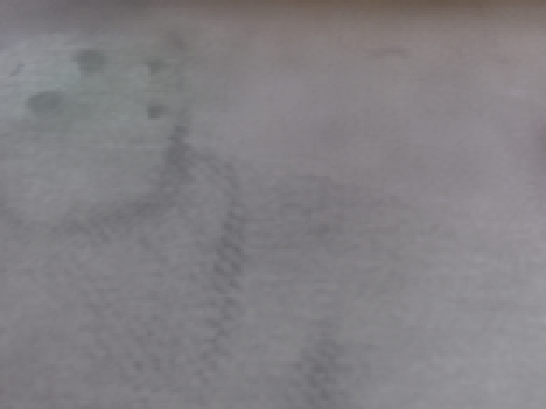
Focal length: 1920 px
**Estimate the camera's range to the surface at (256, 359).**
Approx. 42.6 cm

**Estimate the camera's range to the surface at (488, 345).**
Approx. 42.0 cm

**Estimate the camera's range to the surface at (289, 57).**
Approx. 50.8 cm

